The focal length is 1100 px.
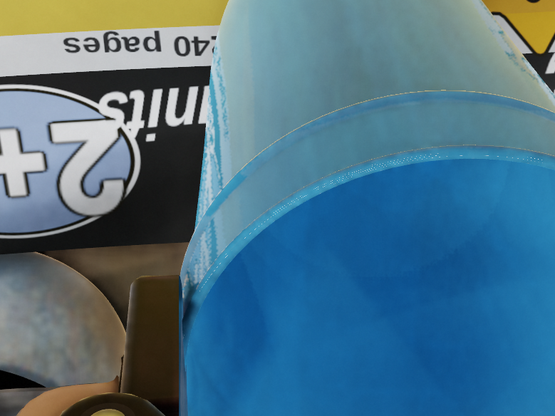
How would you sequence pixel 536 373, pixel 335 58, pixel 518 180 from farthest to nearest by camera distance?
pixel 518 180, pixel 536 373, pixel 335 58

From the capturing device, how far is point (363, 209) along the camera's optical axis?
24.3 cm

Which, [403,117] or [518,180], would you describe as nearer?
[403,117]

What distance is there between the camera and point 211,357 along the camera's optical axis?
176 mm

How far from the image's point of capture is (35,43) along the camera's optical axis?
261 mm

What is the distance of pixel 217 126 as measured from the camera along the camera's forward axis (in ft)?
0.603

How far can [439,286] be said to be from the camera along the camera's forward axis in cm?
21.8

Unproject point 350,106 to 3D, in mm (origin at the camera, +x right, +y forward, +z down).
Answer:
(10, 148, -14)

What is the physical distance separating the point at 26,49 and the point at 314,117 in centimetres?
12.9

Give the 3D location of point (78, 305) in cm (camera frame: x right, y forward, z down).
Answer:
(-5.4, 29.5, 2.6)

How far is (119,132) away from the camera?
27.6 centimetres

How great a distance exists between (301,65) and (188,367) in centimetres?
4.9

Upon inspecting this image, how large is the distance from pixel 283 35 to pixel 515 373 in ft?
0.232

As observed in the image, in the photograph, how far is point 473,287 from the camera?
0.213 meters

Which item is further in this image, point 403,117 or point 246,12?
point 246,12

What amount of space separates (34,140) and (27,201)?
0.018 metres

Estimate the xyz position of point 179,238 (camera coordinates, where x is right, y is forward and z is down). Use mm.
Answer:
(-26, 294, 8)

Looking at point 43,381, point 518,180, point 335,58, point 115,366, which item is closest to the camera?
point 335,58

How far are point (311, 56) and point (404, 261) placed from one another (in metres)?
0.068

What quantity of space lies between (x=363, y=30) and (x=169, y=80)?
0.340 ft

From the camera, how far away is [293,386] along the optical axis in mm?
194

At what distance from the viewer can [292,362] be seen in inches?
7.82

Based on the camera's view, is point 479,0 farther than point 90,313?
No
